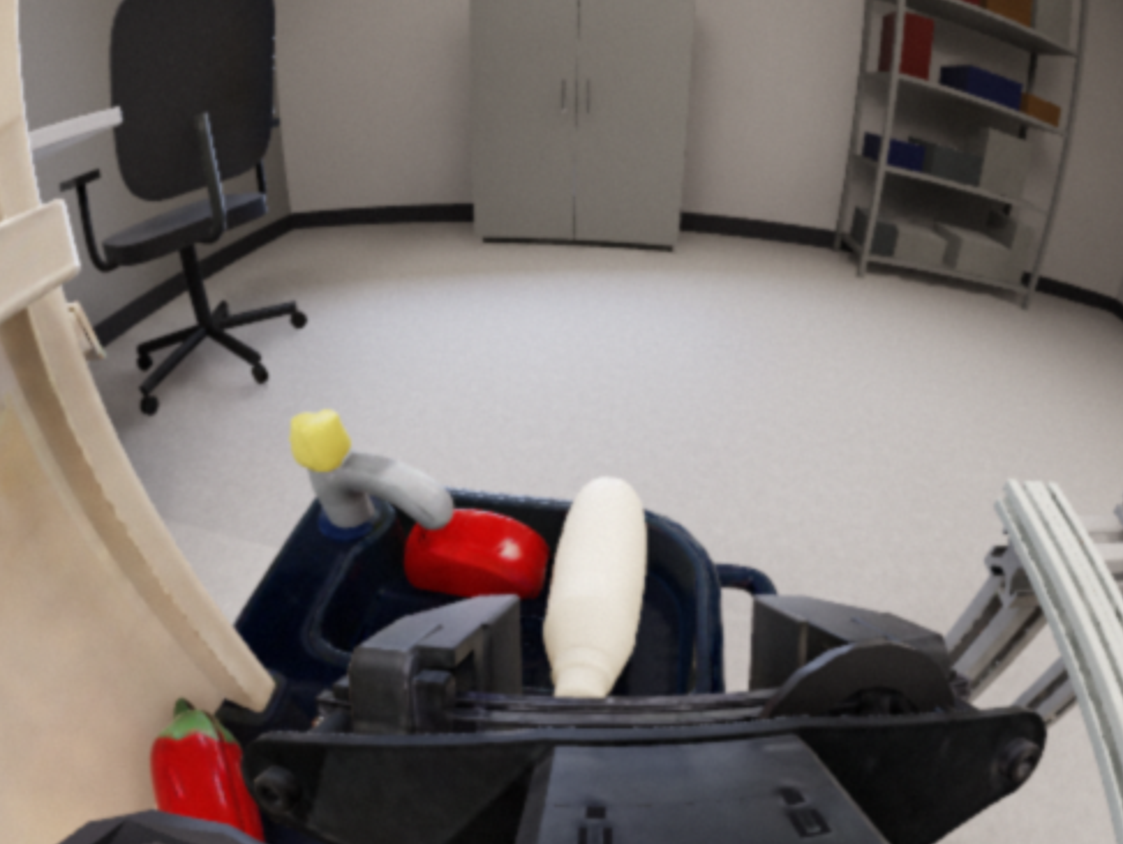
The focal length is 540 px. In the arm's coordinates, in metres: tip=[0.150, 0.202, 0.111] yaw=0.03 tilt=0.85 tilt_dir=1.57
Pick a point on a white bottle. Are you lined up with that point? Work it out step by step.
White bottle: at (578, 660)
Spot straight below the gripper: (620, 744)
Error right in the image ~ -0.014 m
Error up in the image ~ 0.012 m
Image right, in the arm's axes = (cos(yaw), sin(yaw)) = (cos(0.03), sin(0.03)) = (1.000, 0.030)
Image up, in the arm's axes = (-sin(yaw), cos(yaw)) = (-0.030, 1.000)
Move = error right * image right + error up * image up = -0.014 * (1.000, 0.030) + 0.012 * (-0.030, 1.000) = (-0.014, 0.012) m
Goal = tip + move = (0.150, 0.202) + (-0.014, 0.012) = (0.136, 0.214) m
Length of the move = sqrt((-0.014)**2 + 0.012**2) = 0.018 m
Lined up (within 0.02 m)? 0.018 < 0.02, so yes
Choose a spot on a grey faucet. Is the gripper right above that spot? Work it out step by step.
Grey faucet: at (340, 465)
Spot straight below the gripper: (620, 744)
Error right in the image ~ -0.106 m
Error up in the image ~ 0.082 m
Image right, in the arm's axes = (cos(yaw), sin(yaw)) = (cos(0.03), sin(0.03)) = (1.000, 0.030)
Image up, in the arm's axes = (-sin(yaw), cos(yaw)) = (-0.030, 1.000)
Move = error right * image right + error up * image up = -0.106 * (1.000, 0.030) + 0.082 * (-0.030, 1.000) = (-0.108, 0.079) m
Goal = tip + move = (0.150, 0.202) + (-0.108, 0.079) = (0.042, 0.281) m
Length of the move = sqrt((-0.108)**2 + 0.079**2) = 0.134 m
Lined up (within 0.02 m)? 0.134 >= 0.02, so no
